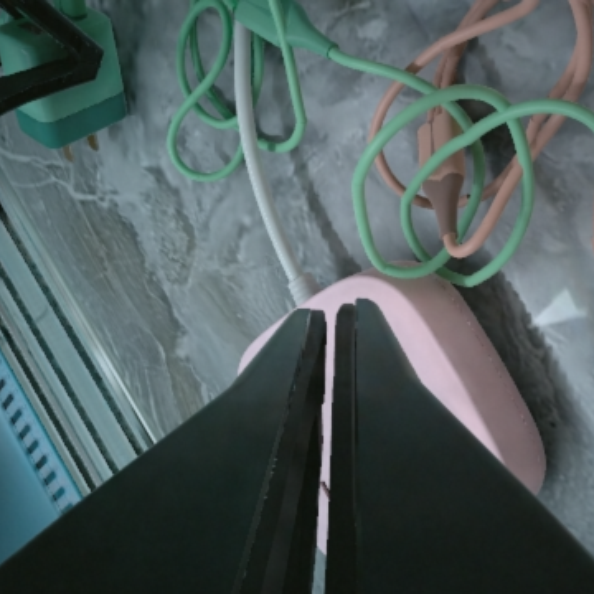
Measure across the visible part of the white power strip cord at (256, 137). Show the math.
Physical size ≈ 8.7 cm
Opposite edges: (234, 34), (287, 277)
Size in the image = √((287 − 234)² + (277 − 34)²) = 249 px
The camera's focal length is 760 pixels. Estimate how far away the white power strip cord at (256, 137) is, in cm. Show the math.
Distance from the camera = focal length × physical size / size in the image = 760 × 8.7 / 249 = 26.6 cm
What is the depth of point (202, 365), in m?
0.35
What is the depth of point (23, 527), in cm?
49.9
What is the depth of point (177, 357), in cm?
35.8
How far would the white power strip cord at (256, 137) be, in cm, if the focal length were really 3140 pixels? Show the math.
Distance from the camera = focal length × physical size / size in the image = 3140 × 8.7 / 249 = 109.7 cm
